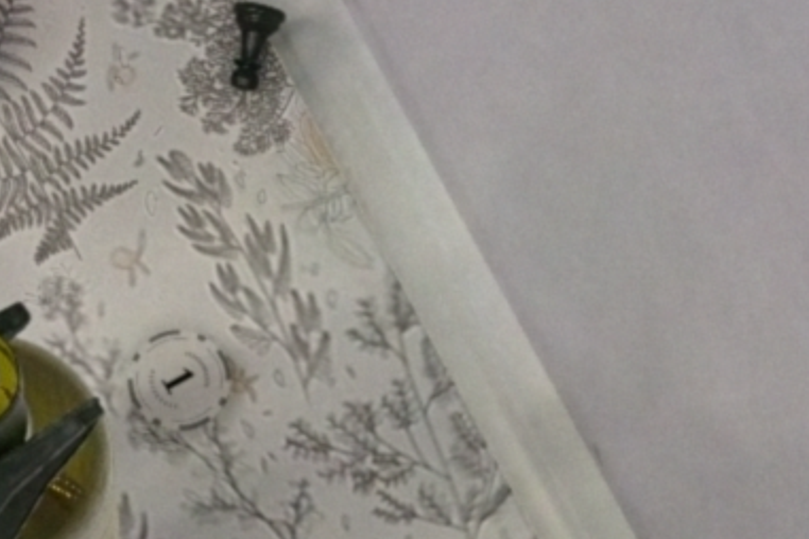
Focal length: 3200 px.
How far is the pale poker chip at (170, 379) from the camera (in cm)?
121.2
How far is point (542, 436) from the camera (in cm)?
122.9
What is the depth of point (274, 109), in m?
1.239
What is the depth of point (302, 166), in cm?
123.4
